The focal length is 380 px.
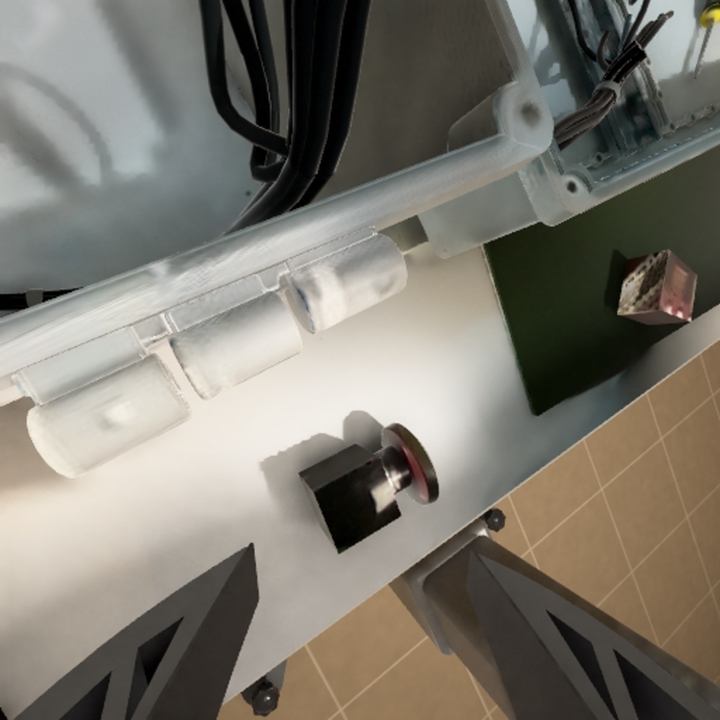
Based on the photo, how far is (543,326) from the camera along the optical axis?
0.221m

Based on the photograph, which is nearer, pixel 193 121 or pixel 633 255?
pixel 193 121

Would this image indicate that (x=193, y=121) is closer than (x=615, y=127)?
Yes

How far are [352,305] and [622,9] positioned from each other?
0.954ft

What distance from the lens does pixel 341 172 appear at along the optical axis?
12.2cm

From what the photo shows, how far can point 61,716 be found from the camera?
4.7cm

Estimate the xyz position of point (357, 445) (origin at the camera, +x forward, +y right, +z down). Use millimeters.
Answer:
(178, -1, 40)

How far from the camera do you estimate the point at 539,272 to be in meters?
0.220

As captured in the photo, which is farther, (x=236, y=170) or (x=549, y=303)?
(x=549, y=303)

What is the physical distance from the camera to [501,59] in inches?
2.69

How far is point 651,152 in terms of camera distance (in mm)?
220

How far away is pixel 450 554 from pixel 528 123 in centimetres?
46.2

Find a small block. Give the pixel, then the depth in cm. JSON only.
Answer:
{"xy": [650, 291], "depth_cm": 22.6}

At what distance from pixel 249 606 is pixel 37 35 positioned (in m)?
0.186

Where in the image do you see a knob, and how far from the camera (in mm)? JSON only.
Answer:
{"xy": [356, 506], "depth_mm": 152}

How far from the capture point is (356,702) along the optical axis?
1.064 meters

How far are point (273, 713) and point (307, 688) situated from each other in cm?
9.6

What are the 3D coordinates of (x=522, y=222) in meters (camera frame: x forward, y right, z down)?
(0.123, 0.052, -0.044)

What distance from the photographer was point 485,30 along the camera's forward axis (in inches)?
2.68
